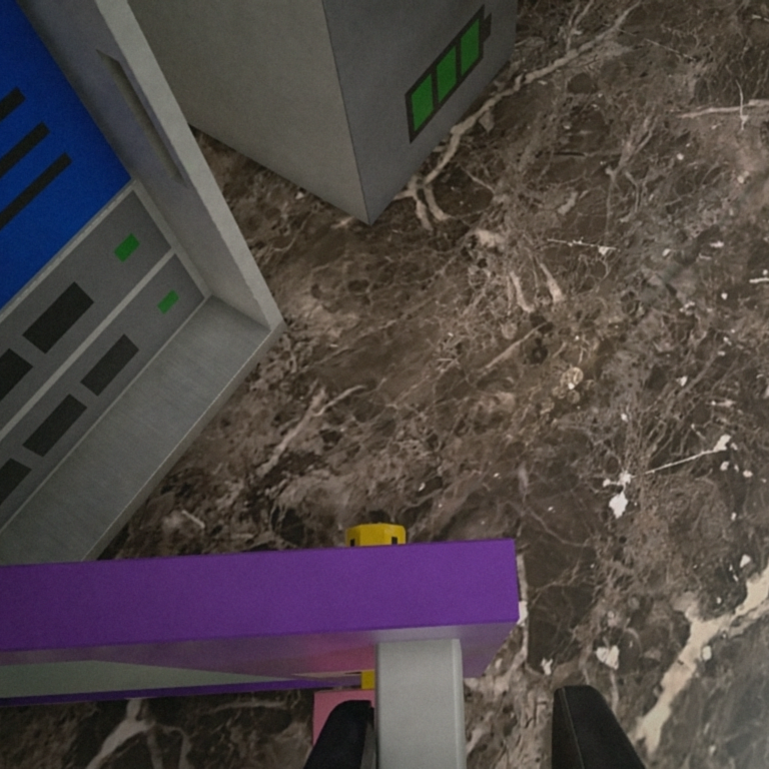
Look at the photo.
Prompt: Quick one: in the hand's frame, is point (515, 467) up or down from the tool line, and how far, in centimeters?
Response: Down 11.3 cm.

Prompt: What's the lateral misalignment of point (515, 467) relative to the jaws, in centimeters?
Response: Right 2.6 cm.

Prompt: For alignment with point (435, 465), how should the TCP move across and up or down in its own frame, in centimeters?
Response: Left 1.0 cm / down 11.2 cm.

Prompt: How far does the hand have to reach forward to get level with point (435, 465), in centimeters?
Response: 21.4 cm.

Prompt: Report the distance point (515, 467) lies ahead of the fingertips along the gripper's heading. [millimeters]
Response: 212 mm.

